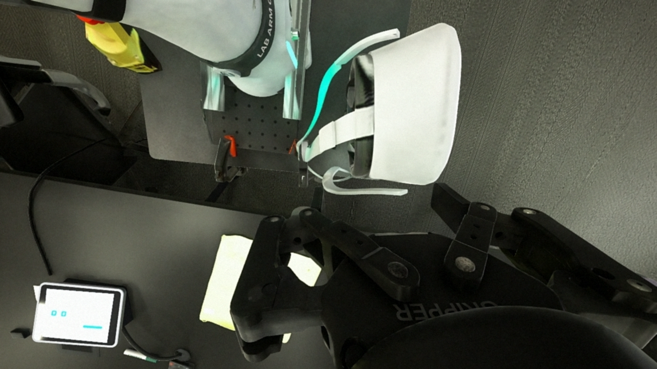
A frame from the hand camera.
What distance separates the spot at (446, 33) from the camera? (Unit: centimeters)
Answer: 18.4 centimeters
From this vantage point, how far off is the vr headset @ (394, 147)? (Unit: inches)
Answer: 8.4 inches
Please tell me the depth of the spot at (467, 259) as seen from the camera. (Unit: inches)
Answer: 2.9 inches
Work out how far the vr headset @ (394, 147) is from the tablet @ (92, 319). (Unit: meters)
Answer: 1.025 meters
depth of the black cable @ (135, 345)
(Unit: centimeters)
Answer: 68.2 centimeters
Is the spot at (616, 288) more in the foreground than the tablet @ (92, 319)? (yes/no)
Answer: Yes
